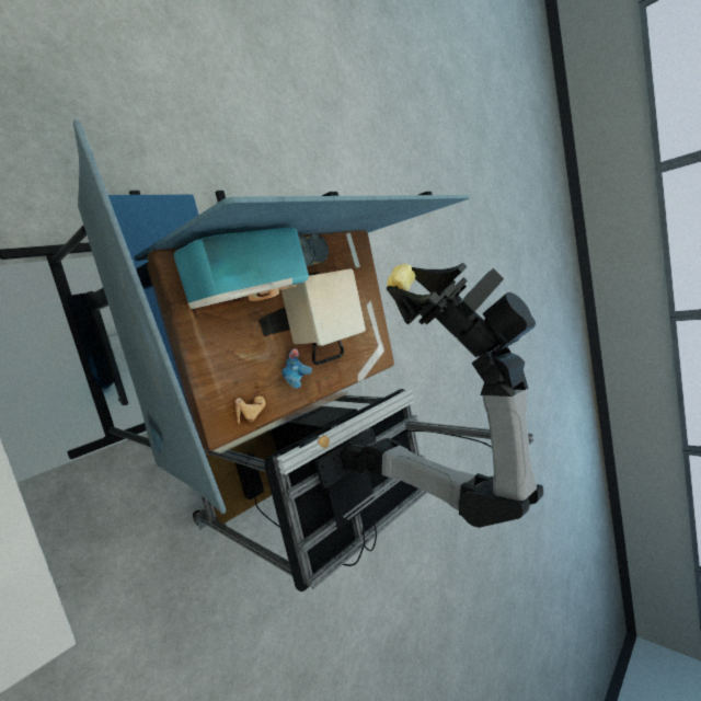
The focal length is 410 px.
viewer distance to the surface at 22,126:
1158 millimeters.
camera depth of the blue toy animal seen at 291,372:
903 millimeters.
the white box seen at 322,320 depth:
894 millimeters.
